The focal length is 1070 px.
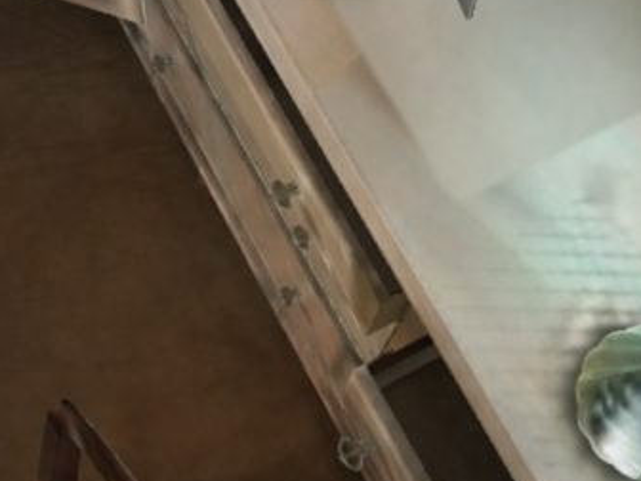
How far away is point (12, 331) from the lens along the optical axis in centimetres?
181.9

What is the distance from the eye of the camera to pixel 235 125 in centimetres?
157.2

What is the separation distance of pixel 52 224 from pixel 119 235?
118 mm

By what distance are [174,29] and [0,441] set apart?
0.725 meters

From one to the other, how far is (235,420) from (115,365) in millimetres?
223

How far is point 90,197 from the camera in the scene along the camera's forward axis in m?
1.907

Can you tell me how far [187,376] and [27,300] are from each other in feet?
1.000

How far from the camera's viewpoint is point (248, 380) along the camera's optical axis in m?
1.822

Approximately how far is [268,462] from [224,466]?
72 millimetres

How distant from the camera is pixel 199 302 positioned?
1860 mm

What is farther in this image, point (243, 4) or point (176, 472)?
point (176, 472)

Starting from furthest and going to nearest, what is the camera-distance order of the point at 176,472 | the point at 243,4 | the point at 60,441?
the point at 176,472 → the point at 243,4 → the point at 60,441

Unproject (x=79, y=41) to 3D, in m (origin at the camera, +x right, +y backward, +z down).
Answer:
(-0.450, -2.005, -0.372)

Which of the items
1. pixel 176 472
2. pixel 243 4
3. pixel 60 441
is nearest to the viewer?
pixel 60 441

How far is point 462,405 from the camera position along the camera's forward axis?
1194mm

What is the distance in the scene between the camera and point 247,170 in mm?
1583

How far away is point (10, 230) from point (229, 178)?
0.425m

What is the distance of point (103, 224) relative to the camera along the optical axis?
1.893 metres

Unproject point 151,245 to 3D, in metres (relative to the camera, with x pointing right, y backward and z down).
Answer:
(-0.296, -1.887, 0.008)

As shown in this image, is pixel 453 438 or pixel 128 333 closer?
pixel 453 438

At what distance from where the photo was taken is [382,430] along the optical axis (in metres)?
1.060

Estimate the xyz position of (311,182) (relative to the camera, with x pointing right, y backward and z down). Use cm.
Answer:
(-0.9, -112.2, -6.1)
